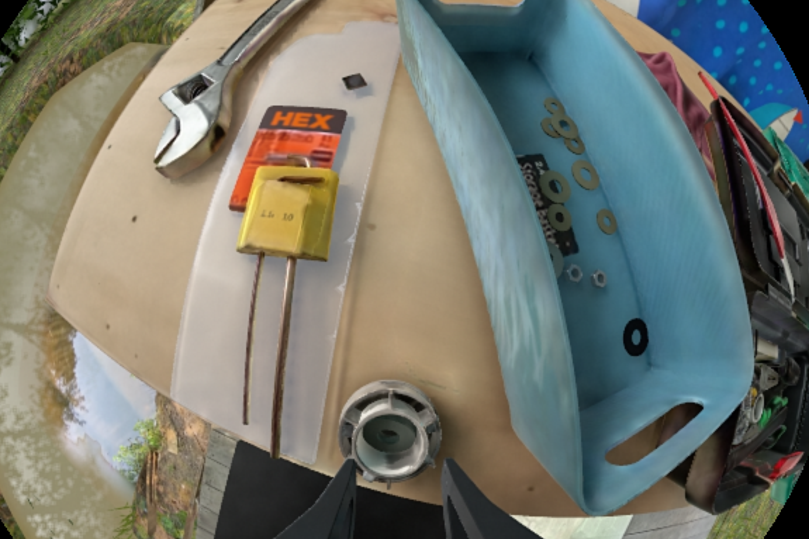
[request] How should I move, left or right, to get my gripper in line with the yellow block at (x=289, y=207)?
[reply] It's left for the yellow block.
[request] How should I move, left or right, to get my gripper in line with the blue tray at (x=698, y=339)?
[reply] It's right for the blue tray.
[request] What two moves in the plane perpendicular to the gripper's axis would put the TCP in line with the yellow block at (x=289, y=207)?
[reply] It's 5.3 cm left and 9.5 cm up.
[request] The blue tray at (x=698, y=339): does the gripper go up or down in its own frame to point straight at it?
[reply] Move up.
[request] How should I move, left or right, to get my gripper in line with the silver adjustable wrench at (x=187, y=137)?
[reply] It's left for the silver adjustable wrench.
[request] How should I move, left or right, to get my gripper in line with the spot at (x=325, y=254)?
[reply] It's left for the spot at (x=325, y=254).
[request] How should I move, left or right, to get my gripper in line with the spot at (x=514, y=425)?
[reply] It's right for the spot at (x=514, y=425).
